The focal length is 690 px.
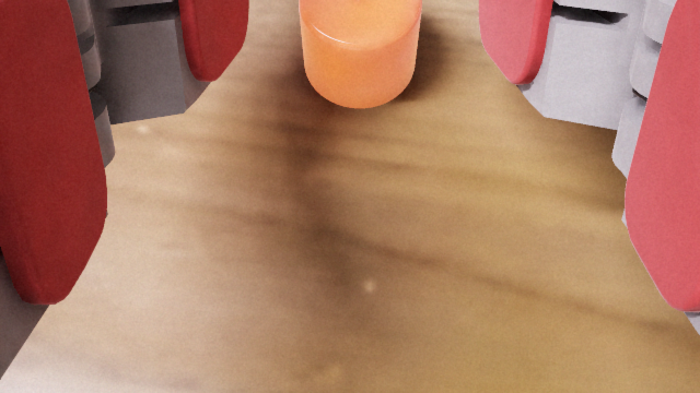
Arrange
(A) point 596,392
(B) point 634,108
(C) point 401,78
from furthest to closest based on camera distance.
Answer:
(C) point 401,78, (A) point 596,392, (B) point 634,108

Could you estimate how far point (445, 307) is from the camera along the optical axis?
0.479 ft

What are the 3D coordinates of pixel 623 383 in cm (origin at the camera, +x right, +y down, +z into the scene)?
(5.6, 3.8, 14.0)

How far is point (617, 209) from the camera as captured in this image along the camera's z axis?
0.506 ft

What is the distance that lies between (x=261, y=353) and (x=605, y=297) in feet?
0.241

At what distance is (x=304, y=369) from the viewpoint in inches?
5.56

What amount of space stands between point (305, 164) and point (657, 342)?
0.085 meters

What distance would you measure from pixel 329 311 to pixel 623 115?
7.3 cm

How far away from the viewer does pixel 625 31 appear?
0.332 ft

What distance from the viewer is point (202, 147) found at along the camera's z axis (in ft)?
0.527

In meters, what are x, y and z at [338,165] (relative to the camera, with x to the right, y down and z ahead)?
(-0.003, -0.007, 0.159)

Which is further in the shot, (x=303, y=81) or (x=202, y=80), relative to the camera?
(x=303, y=81)

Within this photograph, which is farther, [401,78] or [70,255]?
[401,78]

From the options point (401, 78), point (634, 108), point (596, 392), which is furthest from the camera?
point (401, 78)

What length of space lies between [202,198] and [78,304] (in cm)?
3.5

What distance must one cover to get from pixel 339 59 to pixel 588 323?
0.077m

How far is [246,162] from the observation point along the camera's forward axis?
15.9 cm

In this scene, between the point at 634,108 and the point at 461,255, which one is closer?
the point at 634,108

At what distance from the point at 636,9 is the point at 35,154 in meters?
0.082

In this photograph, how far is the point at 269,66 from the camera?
0.555 ft

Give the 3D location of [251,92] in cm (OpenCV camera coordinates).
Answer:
(-2.4, -2.5, 16.6)

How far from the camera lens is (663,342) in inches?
5.63

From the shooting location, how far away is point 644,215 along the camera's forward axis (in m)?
0.076
